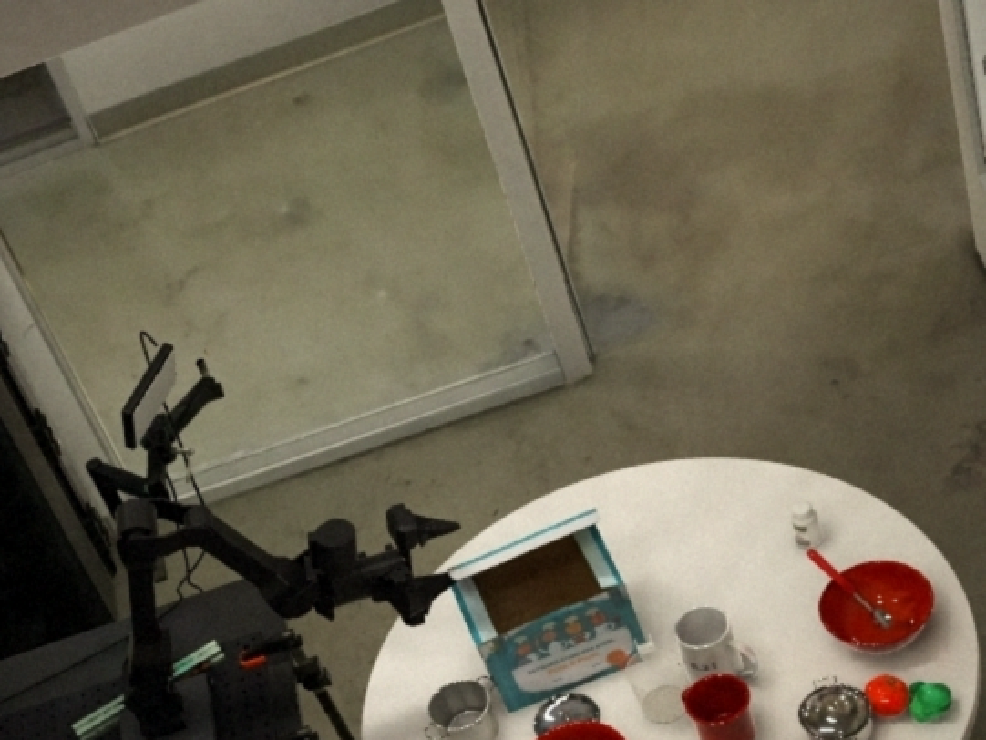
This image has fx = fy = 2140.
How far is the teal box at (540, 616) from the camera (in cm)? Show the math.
Real size ≈ 22.9 cm
Opposite edges: (476, 643), (622, 582)
Size in the image = sqrt((622 - 476)^2 + (643 - 582)^2) = 158 px
Depth = focal length * real size / size in the image = 2140 * 22.9 / 158 = 310.2 cm
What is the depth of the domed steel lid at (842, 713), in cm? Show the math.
Real size ≈ 9.2 cm
Opposite edges: (800, 713), (868, 713)
Size in the image = 868 - 800 = 68 px
Depth = focal length * real size / size in the image = 2140 * 9.2 / 68 = 289.5 cm
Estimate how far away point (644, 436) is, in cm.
461.7
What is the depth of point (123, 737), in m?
3.179
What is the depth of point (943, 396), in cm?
441.3
